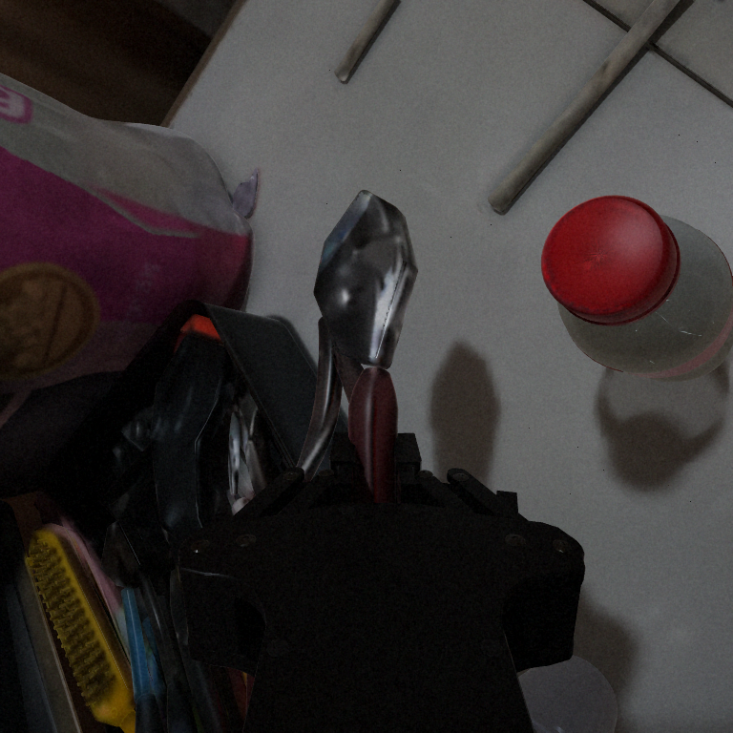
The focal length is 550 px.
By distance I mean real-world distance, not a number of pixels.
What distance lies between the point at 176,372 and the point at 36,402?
89mm

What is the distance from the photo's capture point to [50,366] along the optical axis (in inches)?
13.19

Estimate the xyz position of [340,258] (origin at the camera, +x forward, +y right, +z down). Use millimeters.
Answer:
(206, -10, -40)

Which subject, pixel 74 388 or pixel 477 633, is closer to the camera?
pixel 477 633

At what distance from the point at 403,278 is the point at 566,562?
0.107 metres

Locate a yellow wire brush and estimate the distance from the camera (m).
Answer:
(49,555), 0.405 m

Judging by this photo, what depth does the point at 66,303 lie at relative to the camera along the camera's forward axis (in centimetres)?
32.5

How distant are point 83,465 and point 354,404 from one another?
1.217ft

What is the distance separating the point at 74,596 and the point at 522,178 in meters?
0.409

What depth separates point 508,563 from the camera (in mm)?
116

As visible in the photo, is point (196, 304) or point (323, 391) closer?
point (323, 391)

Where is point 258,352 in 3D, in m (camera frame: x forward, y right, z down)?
(0.363, -0.071, -0.009)

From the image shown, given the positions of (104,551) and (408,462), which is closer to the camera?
(408,462)

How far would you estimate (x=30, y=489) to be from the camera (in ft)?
1.424

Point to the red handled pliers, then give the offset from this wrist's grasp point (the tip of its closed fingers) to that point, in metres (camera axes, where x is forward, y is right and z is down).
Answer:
[361,313], offset (0.006, -0.004, -0.049)

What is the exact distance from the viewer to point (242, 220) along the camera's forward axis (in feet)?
1.446

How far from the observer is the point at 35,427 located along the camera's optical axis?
15.38 inches

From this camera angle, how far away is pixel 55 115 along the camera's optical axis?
1.043 ft

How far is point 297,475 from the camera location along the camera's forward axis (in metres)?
0.159
